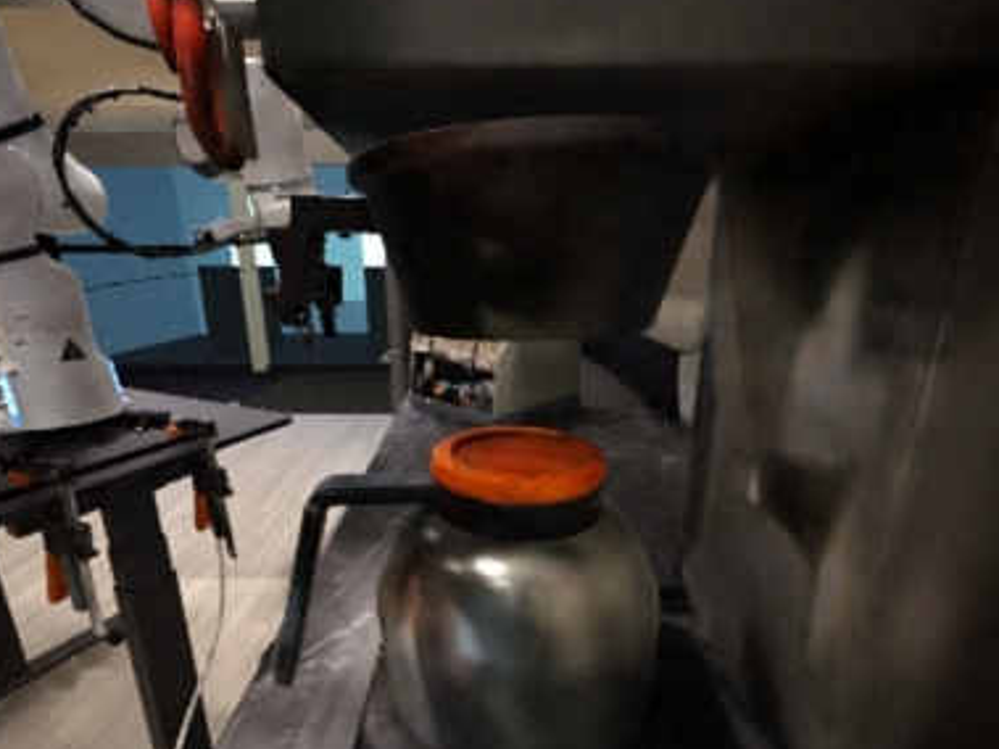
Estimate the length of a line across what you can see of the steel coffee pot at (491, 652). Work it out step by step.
Real span ≈ 19.4 cm
Opposite edges: (293, 562), (658, 628)
Apparent span = sqrt((658 - 293)^2 + (628 - 562)^2) = 371 px
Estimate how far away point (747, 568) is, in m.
0.315
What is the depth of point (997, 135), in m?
0.162
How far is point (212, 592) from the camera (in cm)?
183.6
